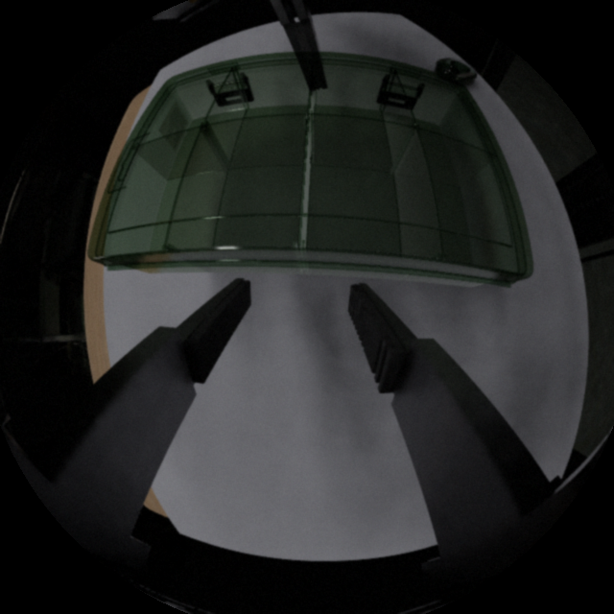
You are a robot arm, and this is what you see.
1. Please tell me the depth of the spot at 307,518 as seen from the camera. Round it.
0.13 m.
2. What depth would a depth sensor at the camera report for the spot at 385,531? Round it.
0.12 m.
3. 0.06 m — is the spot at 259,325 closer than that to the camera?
No.
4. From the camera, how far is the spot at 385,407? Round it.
0.13 m.
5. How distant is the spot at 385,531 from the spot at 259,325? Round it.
0.21 m.
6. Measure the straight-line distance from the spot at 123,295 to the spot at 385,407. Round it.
0.24 m.
